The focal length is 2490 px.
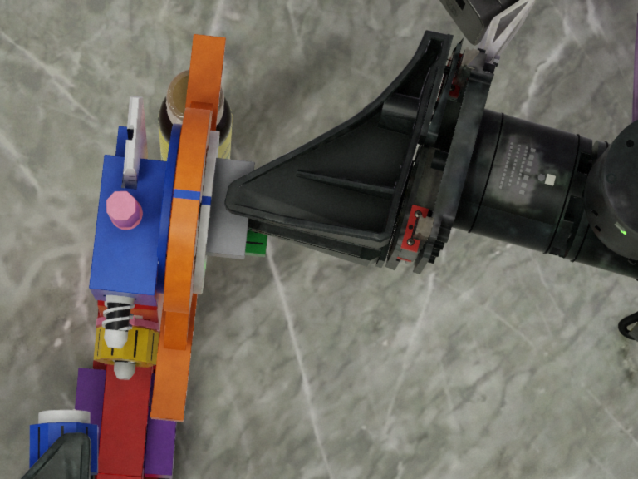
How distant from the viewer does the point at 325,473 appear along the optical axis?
53.81 inches

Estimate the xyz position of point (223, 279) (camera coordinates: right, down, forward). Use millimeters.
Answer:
(-53, 22, 1383)

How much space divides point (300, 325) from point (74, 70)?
192 mm

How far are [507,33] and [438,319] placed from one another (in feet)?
0.90

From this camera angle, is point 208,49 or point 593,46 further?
point 593,46

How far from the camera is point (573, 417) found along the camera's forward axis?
4.523 ft

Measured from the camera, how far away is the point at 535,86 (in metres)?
1.41

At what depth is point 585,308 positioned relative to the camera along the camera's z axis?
4.558 ft

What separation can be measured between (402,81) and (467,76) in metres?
0.03

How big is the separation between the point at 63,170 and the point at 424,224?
334mm

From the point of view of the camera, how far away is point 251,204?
113.5 centimetres

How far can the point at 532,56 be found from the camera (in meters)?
1.41

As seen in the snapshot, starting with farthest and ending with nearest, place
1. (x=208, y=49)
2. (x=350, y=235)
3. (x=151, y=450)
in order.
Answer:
1. (x=151, y=450)
2. (x=208, y=49)
3. (x=350, y=235)

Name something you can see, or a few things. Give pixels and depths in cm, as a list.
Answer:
- bolt (113, 338): 115.9 cm
- pin (127, 204): 110.8 cm
- plate (231, 238): 114.4 cm
- notched strip (137, 133): 112.8 cm

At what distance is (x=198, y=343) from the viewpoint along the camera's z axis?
1.38m

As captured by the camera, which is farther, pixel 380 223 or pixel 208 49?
pixel 208 49

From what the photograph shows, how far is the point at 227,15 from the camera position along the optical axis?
1.41 meters

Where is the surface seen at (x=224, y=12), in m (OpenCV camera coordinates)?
(-0.053, -0.128, 1.409)
